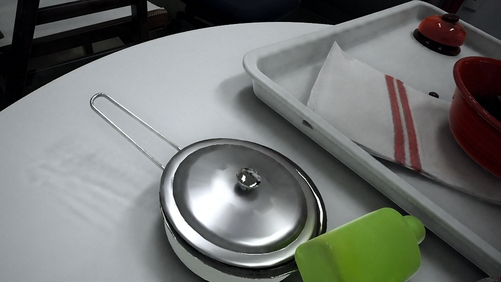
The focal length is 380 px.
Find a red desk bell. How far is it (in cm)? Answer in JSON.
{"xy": [430, 32], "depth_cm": 53.5}
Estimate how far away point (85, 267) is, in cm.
20.0
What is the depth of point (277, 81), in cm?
37.2
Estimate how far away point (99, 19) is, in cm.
100.9
